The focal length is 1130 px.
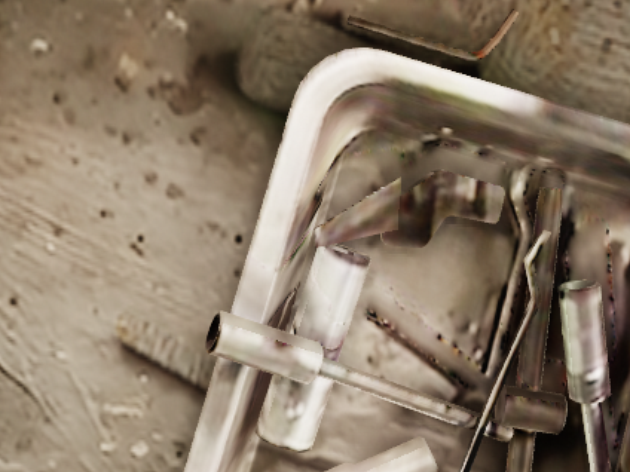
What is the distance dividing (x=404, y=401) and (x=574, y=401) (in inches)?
3.43

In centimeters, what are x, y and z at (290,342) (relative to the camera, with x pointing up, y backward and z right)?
(-4.3, -46.2, -1.0)

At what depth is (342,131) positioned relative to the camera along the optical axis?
49.5 centimetres

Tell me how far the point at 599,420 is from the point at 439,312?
0.278 feet

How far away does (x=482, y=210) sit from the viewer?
0.496m

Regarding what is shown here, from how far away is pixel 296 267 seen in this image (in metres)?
0.495

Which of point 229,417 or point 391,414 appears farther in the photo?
point 391,414

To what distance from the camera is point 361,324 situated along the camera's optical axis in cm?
51.0

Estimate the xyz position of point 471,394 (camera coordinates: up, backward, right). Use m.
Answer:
(-0.072, -0.516, 0.071)

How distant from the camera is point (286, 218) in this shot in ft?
1.556

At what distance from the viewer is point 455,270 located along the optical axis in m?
0.510

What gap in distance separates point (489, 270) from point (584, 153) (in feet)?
0.221

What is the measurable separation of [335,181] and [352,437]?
11.7 cm

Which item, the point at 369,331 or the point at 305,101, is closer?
the point at 305,101

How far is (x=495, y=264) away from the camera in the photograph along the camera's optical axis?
0.511 meters

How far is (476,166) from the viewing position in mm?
507

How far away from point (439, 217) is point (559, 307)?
72 mm

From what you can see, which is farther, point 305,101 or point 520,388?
point 520,388

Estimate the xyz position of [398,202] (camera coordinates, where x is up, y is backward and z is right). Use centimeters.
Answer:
(1.4, -49.4, 3.6)

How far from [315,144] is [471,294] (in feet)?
0.336

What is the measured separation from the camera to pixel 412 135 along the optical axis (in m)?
0.502
